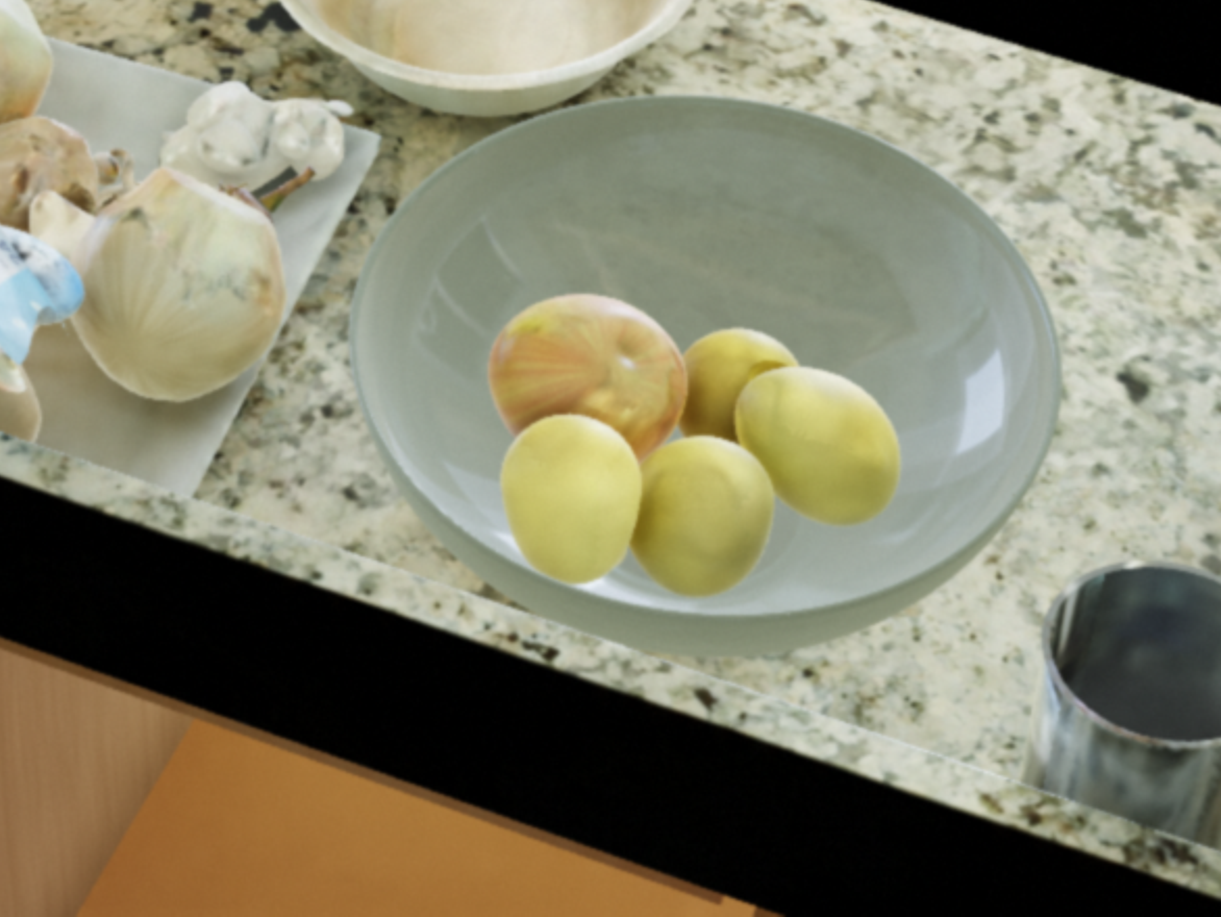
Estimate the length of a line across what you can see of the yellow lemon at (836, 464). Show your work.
True span ≈ 7.6 cm
Opposite edges: (772, 370), (874, 518)
Span in the image = sqrt((874 - 772)^2 + (518 - 370)^2) = 180 px
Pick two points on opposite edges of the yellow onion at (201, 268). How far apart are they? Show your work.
True span ≈ 9.4 cm
Opposite edges: (89, 352), (268, 220)
Span in the image = sqrt((268 - 89)^2 + (352 - 220)^2) = 222 px
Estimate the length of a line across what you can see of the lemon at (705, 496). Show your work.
True span ≈ 6.7 cm
Opposite edges: (692, 597), (714, 437)
Span in the image = sqrt((714 - 692)^2 + (597 - 437)^2) = 162 px
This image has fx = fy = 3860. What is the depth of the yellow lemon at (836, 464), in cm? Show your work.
Depth = focal length * true span / span in the image = 3860 * 7.6 / 180 = 163.0 cm
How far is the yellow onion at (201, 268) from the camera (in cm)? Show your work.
Depth = focal length * true span / span in the image = 3860 * 9.4 / 222 = 163.4 cm
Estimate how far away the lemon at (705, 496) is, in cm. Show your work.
Depth = focal length * true span / span in the image = 3860 * 6.7 / 162 = 159.6 cm
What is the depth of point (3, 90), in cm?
171.0
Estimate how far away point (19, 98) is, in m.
1.720
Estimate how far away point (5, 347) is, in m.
1.515
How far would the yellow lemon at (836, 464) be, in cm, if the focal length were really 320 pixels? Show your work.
Depth = focal length * true span / span in the image = 320 * 7.6 / 180 = 13.5 cm
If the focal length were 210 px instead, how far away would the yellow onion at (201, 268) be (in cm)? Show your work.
Depth = focal length * true span / span in the image = 210 * 9.4 / 222 = 8.9 cm
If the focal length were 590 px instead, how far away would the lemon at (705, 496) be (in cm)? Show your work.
Depth = focal length * true span / span in the image = 590 * 6.7 / 162 = 24.4 cm
